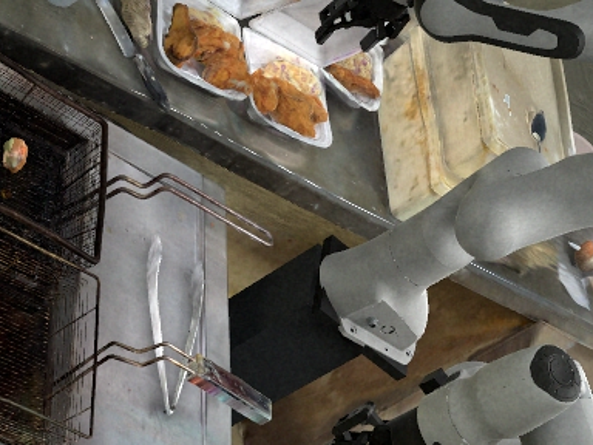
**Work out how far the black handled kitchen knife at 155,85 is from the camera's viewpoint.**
about 2.76 m

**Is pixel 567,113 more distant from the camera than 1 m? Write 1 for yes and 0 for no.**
1

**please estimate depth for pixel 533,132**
about 3.12 m

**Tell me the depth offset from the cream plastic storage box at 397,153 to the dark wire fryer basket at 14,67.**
about -0.71 m

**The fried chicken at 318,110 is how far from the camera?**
about 2.98 m

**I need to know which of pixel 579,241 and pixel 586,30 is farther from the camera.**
pixel 579,241

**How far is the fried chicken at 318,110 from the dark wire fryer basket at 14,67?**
about 0.70 m

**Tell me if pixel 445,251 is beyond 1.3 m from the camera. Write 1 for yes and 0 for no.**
1

